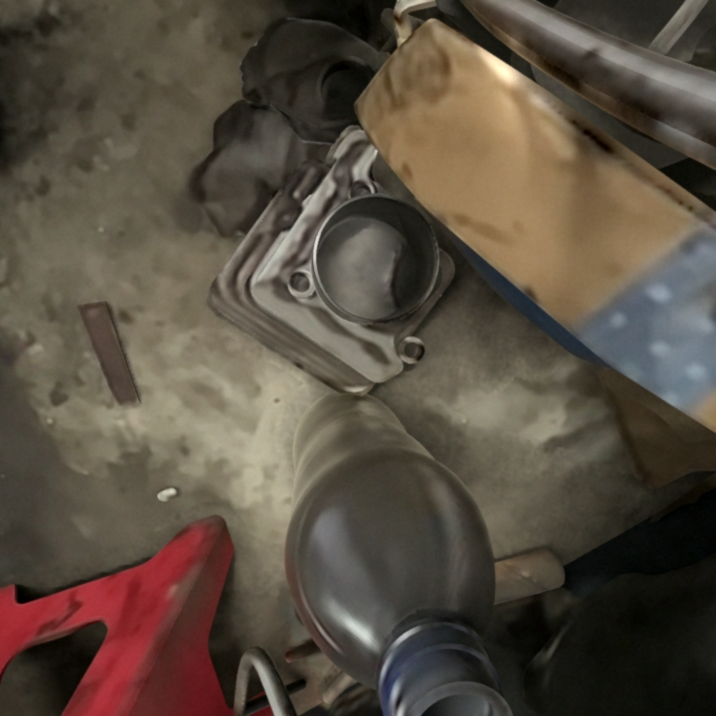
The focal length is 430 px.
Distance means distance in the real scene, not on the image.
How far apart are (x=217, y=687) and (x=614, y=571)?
1.078 feet

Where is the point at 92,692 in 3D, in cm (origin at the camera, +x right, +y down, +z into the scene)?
(-15.4, 19.5, 25.2)

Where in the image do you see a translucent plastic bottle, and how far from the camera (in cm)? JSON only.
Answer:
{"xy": [379, 501], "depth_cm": 15.0}

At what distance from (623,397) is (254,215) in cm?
34.0

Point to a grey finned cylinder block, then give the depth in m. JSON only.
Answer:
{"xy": [324, 309], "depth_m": 0.291}

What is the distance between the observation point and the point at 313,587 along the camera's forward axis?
5.68 inches

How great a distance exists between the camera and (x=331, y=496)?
160mm

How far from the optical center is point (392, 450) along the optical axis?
0.18 m

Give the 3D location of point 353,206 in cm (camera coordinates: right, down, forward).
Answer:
(-0.2, -8.9, 25.3)

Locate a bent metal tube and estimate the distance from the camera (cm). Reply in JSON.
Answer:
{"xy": [656, 80], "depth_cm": 11.0}

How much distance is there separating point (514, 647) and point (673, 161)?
1.166ft

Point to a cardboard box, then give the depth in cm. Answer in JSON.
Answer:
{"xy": [654, 331], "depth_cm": 19.4}

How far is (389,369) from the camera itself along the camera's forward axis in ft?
0.98

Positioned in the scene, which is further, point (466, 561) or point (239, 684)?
point (239, 684)

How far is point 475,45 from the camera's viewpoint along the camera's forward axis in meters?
0.17

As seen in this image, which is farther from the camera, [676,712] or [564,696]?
[564,696]

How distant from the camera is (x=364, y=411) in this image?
27.7cm

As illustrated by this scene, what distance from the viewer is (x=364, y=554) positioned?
0.14 meters

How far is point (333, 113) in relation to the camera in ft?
1.02

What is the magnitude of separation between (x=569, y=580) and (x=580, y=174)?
0.35 m
